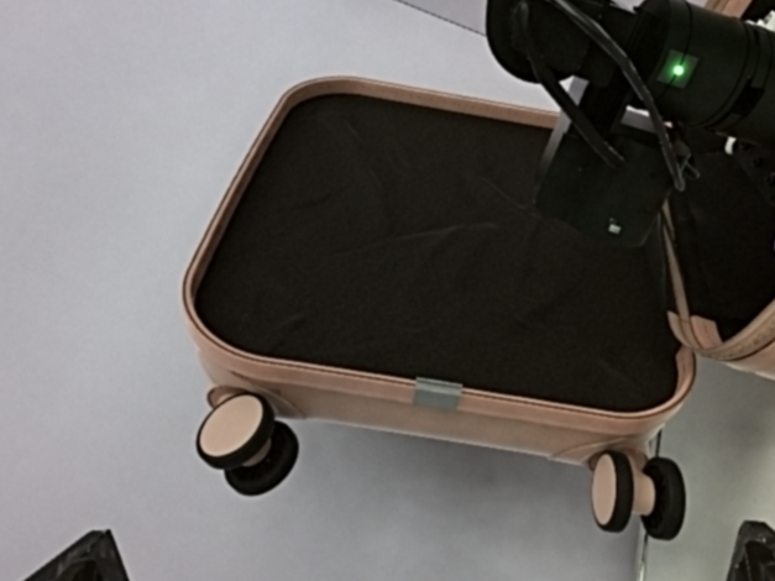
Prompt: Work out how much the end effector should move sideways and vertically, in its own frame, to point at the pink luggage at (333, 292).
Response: Move 86 millimeters to the left and 184 millimeters down.

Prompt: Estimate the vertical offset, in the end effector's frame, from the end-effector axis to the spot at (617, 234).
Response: The gripper's vertical error to the spot at (617, 234), expressed in its own frame, is 65 millimeters down.

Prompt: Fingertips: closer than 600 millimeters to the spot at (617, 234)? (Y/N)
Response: Y

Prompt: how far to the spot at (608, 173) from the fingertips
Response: That's about 269 millimeters.

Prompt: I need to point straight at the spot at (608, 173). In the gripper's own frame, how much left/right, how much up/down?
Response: To center the spot at (608, 173) on the tool axis, the gripper moves 92 millimeters to the right and 31 millimeters down.

